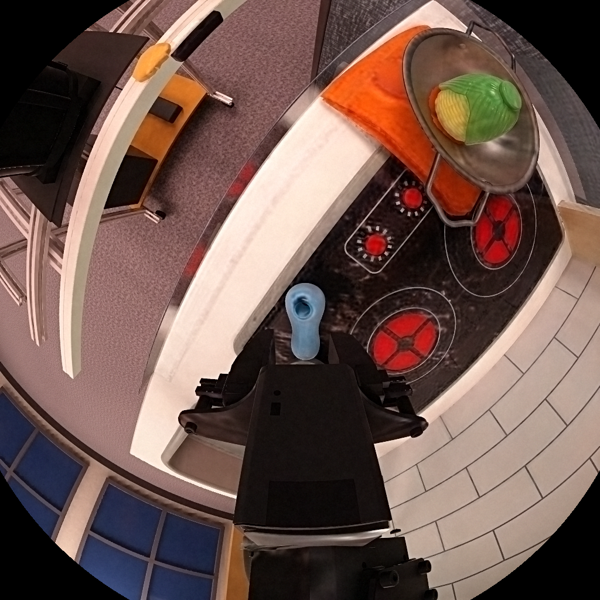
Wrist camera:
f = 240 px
> Could you check if the scoop at 303,341 is closer to the camera than 300 mm?
yes
> Need to know the nearer one: the point at 217,138 or the silver metal pan at 501,162.
the silver metal pan at 501,162
> So which is further, the point at 507,164 or the point at 483,342?
the point at 483,342
> Does the gap between the lens and the corn at 471,121 exceed 150 mm?
no
